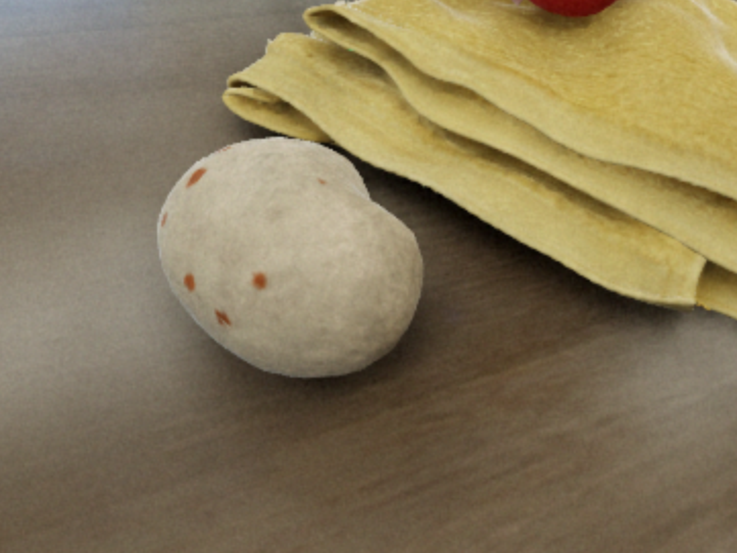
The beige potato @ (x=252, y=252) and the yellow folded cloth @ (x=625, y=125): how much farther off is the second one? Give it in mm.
46 mm
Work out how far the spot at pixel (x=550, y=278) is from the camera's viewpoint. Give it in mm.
132 mm
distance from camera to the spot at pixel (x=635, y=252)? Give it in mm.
126 mm
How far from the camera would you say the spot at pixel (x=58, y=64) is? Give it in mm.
199 mm
